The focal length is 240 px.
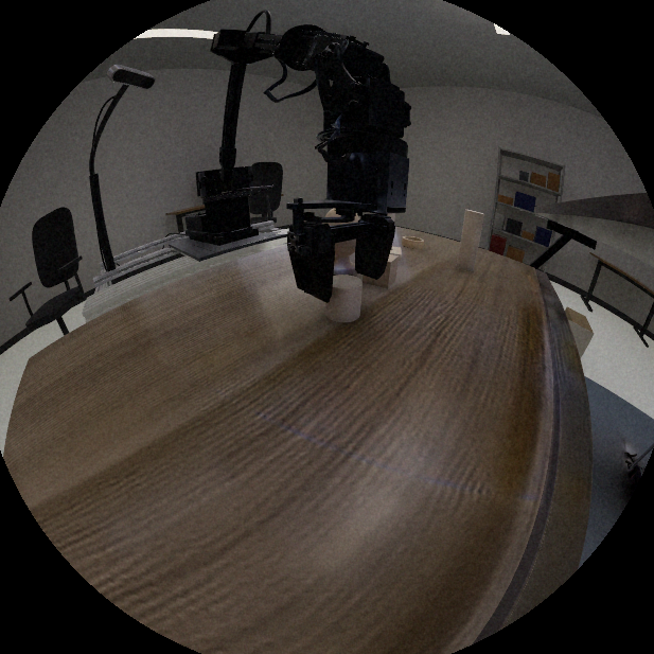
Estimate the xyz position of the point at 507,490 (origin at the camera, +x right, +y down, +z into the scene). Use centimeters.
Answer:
(8.4, 7.5, 7.0)

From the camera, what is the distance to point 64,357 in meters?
0.137

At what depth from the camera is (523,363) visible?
142mm

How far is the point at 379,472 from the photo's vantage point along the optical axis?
0.089 metres

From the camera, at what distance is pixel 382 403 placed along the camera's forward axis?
12.2 cm

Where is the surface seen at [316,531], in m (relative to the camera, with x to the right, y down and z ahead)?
(-0.004, 0.077, 0.067)

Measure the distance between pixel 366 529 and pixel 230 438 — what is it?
0.244ft

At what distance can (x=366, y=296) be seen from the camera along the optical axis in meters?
0.228

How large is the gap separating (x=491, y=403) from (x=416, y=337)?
75 millimetres

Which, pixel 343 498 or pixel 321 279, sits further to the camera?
pixel 321 279

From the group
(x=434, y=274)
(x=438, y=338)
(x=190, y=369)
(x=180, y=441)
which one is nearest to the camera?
(x=180, y=441)

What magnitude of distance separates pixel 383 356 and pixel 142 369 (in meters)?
0.173

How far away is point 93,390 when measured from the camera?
0.113 meters

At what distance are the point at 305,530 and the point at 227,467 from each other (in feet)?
0.145

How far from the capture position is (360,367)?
14.6cm

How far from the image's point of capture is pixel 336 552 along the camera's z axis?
0.196 feet

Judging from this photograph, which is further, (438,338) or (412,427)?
(438,338)

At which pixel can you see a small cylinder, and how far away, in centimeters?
(351,300), 17.8 centimeters
